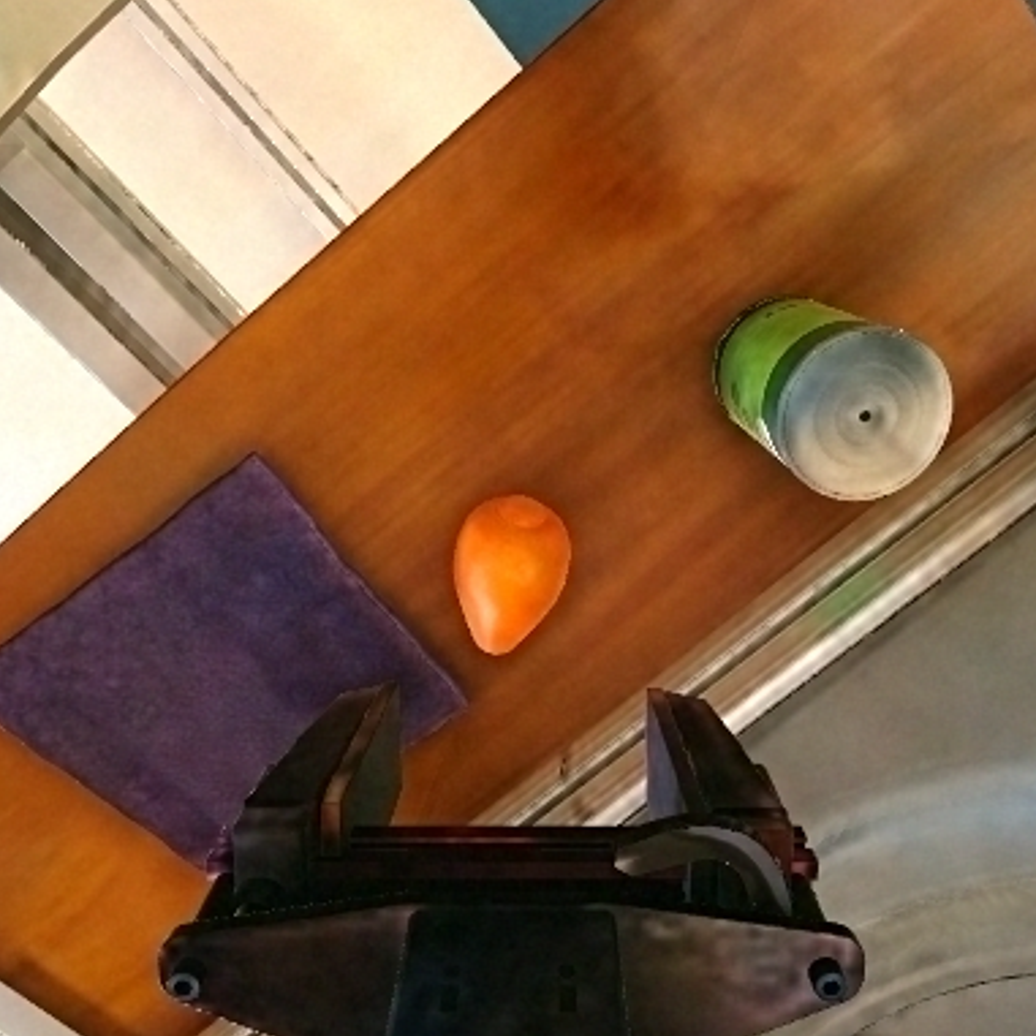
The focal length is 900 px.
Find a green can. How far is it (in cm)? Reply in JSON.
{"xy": [841, 390], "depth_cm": 21.4}
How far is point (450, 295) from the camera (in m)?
0.255
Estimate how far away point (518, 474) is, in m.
0.272
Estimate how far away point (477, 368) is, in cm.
26.2
